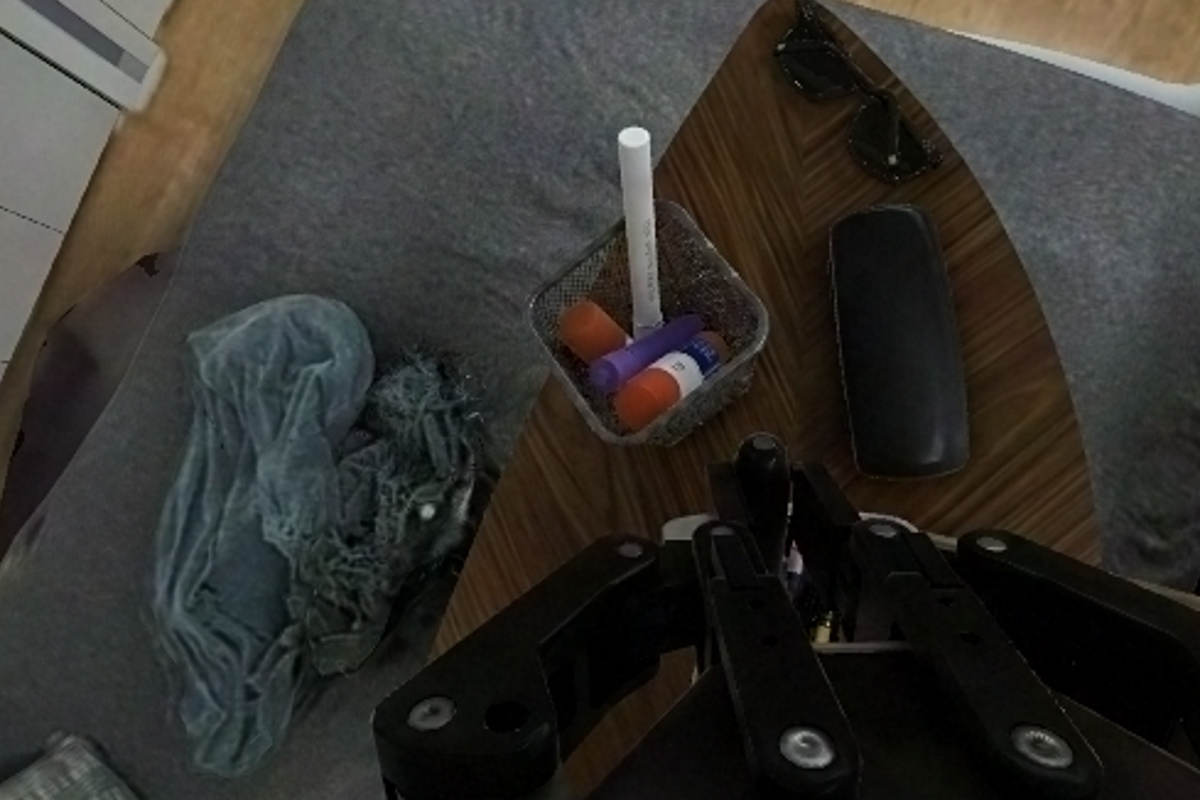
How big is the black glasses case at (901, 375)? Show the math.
Actual span ~ 15.8 cm
Opposite edges: (882, 204), (913, 480)
Apparent span = sqrt((913 - 882)**2 + (480 - 204)**2) = 278 px
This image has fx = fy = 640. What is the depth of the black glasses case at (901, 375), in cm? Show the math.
Distance from the camera = focal length * actual span / apparent span = 640 * 15.8 / 278 = 36.4 cm
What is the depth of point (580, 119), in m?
0.947
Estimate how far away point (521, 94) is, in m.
0.968
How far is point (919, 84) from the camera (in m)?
0.876
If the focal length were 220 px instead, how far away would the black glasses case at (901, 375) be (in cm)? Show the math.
Distance from the camera = focal length * actual span / apparent span = 220 * 15.8 / 278 = 12.5 cm
